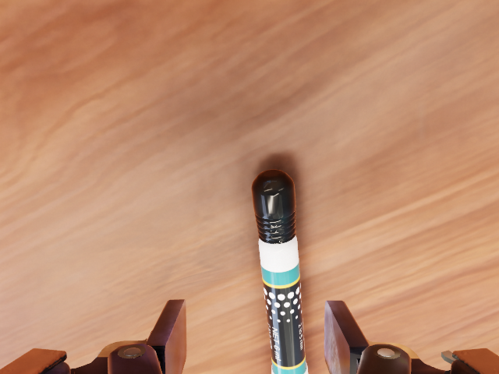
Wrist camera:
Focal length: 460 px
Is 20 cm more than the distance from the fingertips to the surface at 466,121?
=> Yes.
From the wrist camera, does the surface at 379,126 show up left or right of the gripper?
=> Right.
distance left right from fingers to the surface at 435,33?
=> 6.5 cm right.
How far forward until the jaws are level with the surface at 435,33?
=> Approx. 1.8 cm.
